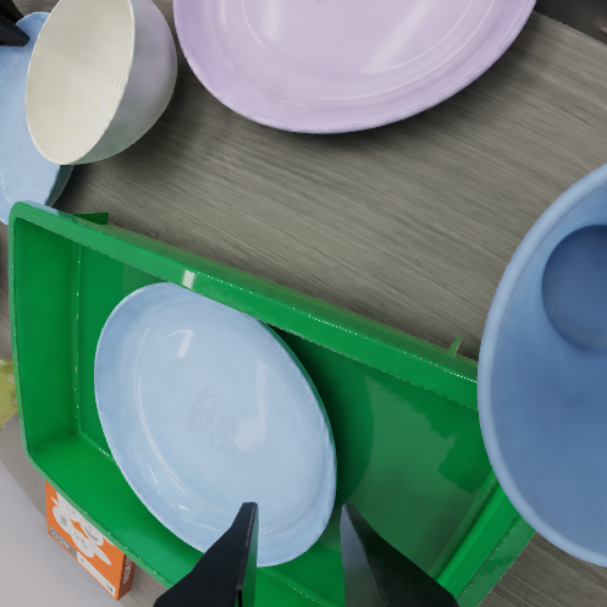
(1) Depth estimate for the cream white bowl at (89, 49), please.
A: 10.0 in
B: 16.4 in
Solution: A
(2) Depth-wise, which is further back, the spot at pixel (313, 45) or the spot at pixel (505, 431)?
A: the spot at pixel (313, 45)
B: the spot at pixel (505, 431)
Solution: A
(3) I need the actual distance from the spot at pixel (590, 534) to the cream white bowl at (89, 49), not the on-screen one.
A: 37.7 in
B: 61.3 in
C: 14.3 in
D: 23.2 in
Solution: C
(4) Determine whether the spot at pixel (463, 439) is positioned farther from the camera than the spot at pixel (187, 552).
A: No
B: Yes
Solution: A
